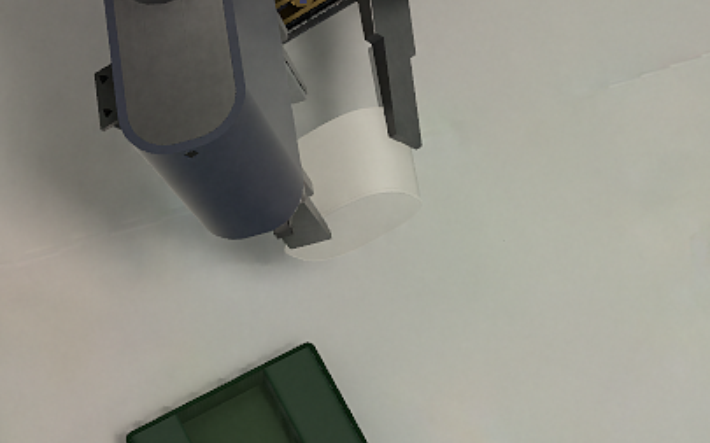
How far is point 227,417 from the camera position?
3.625 ft

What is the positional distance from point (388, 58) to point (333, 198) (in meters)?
0.070

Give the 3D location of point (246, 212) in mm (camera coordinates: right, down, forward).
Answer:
(-41, -3, 838)

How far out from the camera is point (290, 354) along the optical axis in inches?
42.74

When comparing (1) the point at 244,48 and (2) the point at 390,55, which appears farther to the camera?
(2) the point at 390,55

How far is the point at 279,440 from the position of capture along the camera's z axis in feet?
3.616

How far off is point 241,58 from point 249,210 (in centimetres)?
6.9

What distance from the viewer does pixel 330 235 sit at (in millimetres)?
960

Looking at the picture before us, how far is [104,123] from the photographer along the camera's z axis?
0.898 meters

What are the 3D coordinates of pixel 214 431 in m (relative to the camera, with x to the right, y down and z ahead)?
(-0.070, 0.105, 1.102)

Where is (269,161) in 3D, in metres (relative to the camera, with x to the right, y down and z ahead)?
(-0.032, -0.022, 0.821)

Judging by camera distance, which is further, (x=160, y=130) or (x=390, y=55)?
(x=390, y=55)

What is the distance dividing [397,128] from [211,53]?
0.191m

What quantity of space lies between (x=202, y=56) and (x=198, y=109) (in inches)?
0.84

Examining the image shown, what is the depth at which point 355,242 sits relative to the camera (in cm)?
100.2

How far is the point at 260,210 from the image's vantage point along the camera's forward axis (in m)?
0.840

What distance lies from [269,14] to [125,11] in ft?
0.258

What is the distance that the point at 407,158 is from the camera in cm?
98.0

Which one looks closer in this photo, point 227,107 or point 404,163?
point 227,107

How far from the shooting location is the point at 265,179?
2.707 feet

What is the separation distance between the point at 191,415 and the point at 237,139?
13.03 inches
